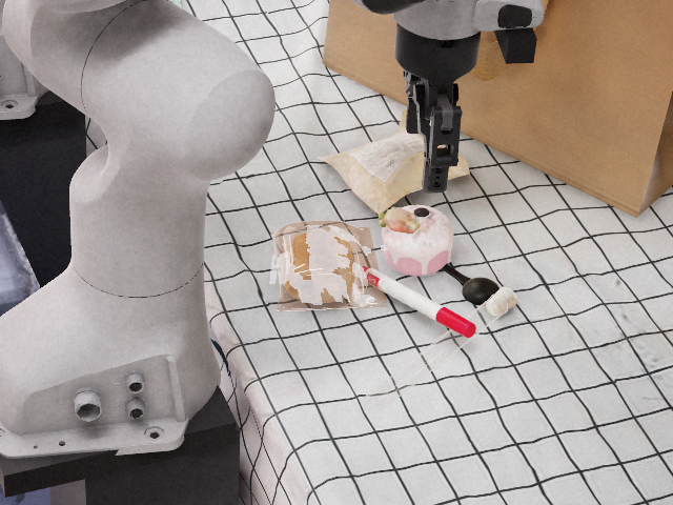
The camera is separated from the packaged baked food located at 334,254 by 1.89 metres.
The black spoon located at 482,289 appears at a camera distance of 1.92 metres.
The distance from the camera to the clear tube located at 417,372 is 1.82 metres.
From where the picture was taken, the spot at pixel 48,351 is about 1.69 metres away.
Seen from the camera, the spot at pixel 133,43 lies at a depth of 1.52 metres.
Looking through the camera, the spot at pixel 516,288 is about 1.94 metres away.
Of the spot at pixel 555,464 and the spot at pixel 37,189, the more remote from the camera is the spot at pixel 37,189.
